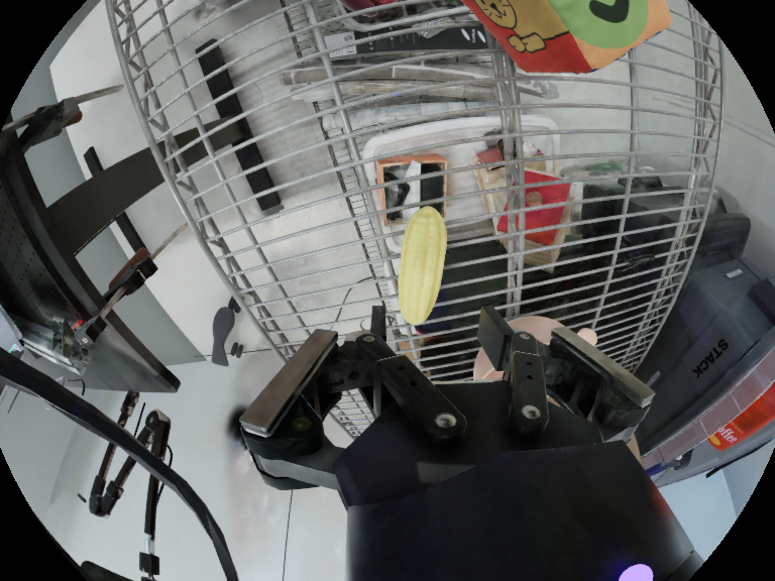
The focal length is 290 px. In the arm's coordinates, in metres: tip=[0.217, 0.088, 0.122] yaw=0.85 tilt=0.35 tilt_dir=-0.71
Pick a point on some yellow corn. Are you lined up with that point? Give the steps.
Yellow corn: pixel (418, 262)
Where the gripper would land: (424, 277)
Offset right in the image ≈ -0.005 m
Offset up in the image ≈ 0.012 m
Image right, in the arm's axes = (cos(yaw), sin(yaw)) = (cos(0.85), sin(0.85)) = (0.660, 0.751)
Image up, in the arm's axes = (-sin(yaw), cos(yaw)) = (-0.751, 0.660)
Move = offset right × image right + offset up × image up = -0.005 × (0.660, 0.751) + 0.012 × (-0.751, 0.660) = (-0.012, 0.004) m
Goal = tip + move = (0.217, 0.088) + (-0.012, 0.004) = (0.205, 0.092) m
Length of the move = √((-0.012)² + 0.004²) = 0.013 m
Lined up (within 0.02 m)? 0.013 < 0.02, so yes
